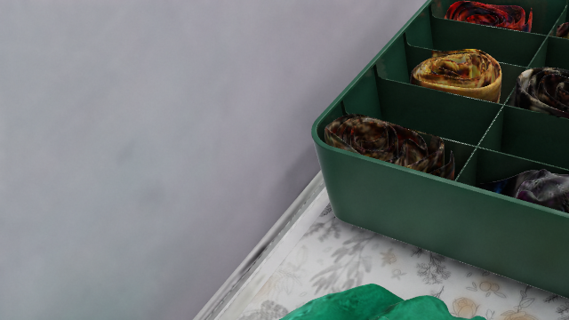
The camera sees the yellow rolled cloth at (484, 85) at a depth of 57.1 centimetres.
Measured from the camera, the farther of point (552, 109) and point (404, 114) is point (404, 114).
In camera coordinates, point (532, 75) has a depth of 56.7 centimetres.
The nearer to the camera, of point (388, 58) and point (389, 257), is point (389, 257).
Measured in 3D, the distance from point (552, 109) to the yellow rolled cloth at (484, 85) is 6.6 centimetres.
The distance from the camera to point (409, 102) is 59.4 centimetres.
